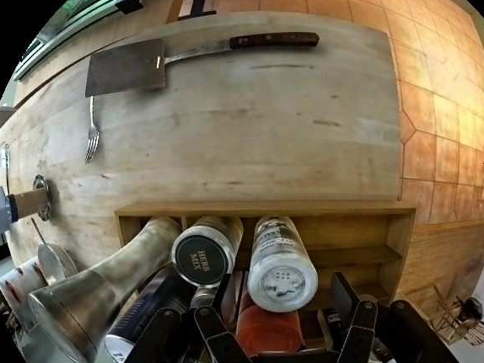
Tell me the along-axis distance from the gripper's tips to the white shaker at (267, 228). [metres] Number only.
0.047
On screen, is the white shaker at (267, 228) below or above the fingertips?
above
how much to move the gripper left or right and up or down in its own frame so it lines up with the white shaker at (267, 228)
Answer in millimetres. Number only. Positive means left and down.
12, -24
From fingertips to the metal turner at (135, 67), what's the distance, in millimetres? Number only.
298
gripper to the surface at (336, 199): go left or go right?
right
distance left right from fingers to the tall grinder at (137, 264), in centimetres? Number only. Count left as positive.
13.0
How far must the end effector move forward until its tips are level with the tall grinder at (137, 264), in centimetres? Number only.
0.7
